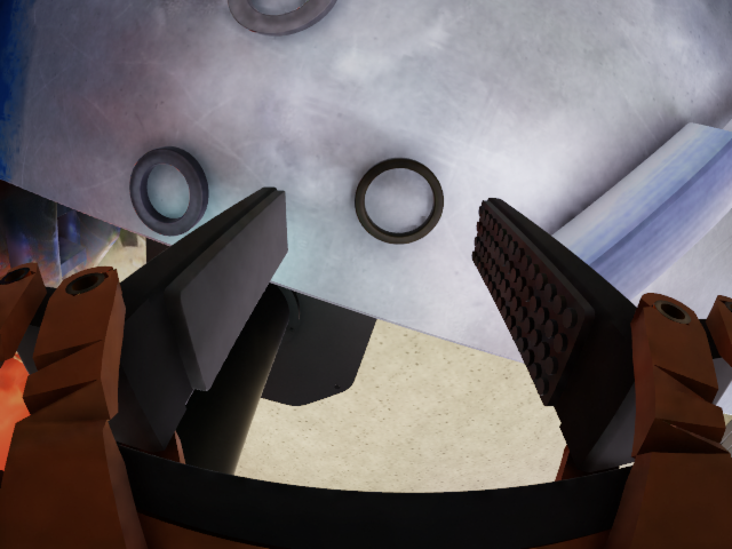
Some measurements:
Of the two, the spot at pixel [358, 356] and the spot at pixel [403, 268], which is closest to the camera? spot at pixel [403, 268]
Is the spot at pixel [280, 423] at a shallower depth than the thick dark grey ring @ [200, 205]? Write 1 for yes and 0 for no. 0
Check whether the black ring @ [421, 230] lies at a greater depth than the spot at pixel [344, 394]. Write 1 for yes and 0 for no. 0
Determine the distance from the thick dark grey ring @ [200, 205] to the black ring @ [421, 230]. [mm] 94
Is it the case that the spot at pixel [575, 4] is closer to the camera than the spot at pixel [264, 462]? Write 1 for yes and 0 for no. 1
